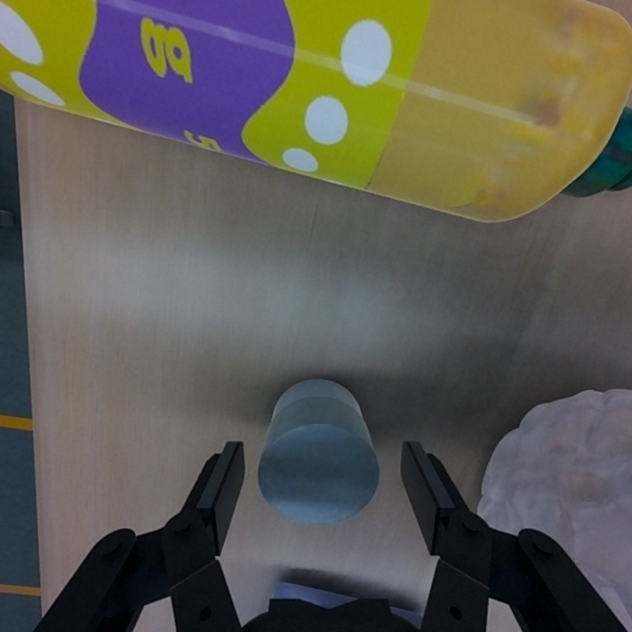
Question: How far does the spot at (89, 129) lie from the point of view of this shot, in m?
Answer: It's about 0.127 metres away.

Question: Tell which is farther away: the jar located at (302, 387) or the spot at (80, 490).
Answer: The spot at (80, 490) is farther.

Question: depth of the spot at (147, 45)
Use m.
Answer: Roughly 0.072 metres.

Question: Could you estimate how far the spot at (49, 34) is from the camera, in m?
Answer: The camera is 0.073 metres from the spot at (49, 34).

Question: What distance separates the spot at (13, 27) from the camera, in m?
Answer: About 0.073 metres from the camera.

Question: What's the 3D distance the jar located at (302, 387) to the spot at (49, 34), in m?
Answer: ~0.150 metres

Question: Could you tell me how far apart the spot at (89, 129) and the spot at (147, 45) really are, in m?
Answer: Around 0.083 metres.

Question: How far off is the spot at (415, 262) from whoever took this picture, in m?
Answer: It's roughly 0.143 metres from the lens.

